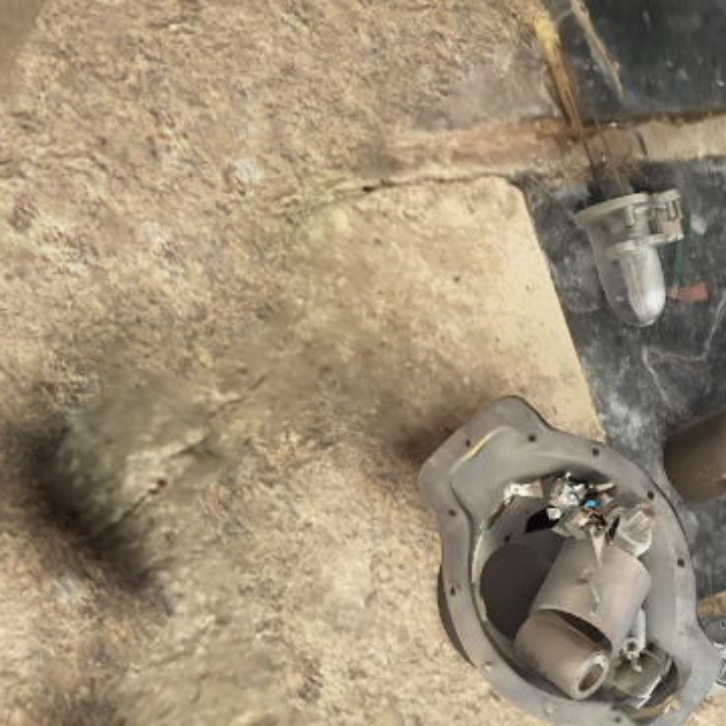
- the small brown bushing tube near x=545, y=644 size along longest axis: 0.11 m.
- width (the small brown bushing tube near x=545, y=644): 0.07 m.
- farther from lens, the silver starter motor housing near x=628, y=273 or the small brown bushing tube near x=545, y=644: The silver starter motor housing.
